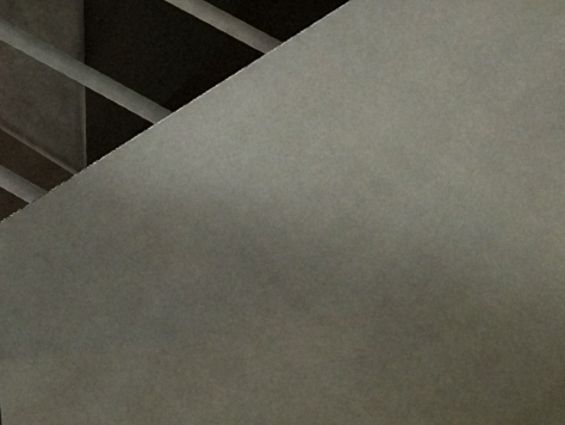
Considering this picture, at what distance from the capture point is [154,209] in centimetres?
69.6

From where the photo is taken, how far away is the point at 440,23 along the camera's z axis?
2.384ft

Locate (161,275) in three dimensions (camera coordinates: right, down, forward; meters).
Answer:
(-0.017, 0.009, 0.689)

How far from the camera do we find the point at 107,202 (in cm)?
69.5

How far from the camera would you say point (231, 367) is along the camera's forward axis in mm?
682

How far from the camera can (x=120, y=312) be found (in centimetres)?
68.4

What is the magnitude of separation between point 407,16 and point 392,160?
0.028 meters

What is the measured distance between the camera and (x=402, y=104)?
0.716 m

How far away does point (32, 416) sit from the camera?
2.202ft

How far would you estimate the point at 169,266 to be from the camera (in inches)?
27.19

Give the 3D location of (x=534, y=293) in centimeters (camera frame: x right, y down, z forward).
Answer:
(3.7, 1.2, 69.9)

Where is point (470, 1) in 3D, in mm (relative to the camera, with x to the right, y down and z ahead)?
(28, -32, 730)

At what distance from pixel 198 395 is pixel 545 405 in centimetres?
5.0

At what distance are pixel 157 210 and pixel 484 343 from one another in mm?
51

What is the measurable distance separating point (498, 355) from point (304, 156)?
1.68 inches

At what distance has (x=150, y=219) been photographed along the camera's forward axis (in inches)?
27.36

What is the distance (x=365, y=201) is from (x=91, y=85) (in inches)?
2.83

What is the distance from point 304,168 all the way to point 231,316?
0.030 metres
